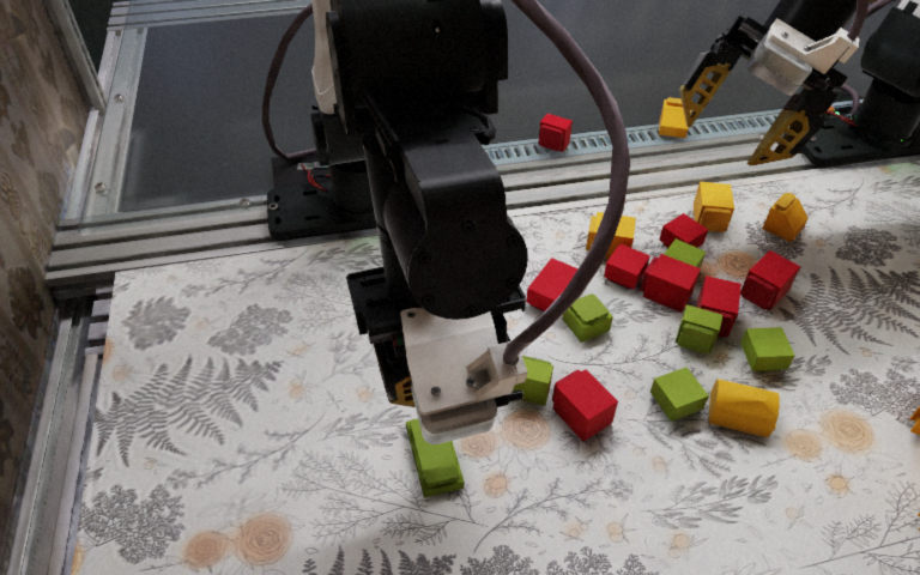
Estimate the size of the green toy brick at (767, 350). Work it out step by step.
True size ≈ 3.7 cm
Opposite edges: (766, 328), (768, 371)
Size in pixels = √((768 - 766)² + (371 - 328)²) = 43 px
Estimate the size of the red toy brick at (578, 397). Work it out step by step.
True size ≈ 5.4 cm
Opposite edges: (560, 378), (606, 427)
Size in pixels = √((606 - 560)² + (427 - 378)²) = 67 px
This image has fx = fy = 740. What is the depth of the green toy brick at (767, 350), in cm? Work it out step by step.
Distance from the camera = focal length × true size / size in pixels = 740 × 3.7 / 43 = 63.7 cm
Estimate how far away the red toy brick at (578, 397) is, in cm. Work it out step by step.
Distance from the camera = focal length × true size / size in pixels = 740 × 5.4 / 67 = 59.6 cm
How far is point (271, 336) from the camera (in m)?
0.666
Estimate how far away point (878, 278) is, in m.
0.717
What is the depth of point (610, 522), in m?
0.544
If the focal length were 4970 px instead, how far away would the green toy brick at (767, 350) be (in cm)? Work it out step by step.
Distance from the camera = focal length × true size / size in pixels = 4970 × 3.7 / 43 = 427.7 cm
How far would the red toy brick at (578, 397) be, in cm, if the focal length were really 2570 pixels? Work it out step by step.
Distance from the camera = focal length × true size / size in pixels = 2570 × 5.4 / 67 = 207.1 cm
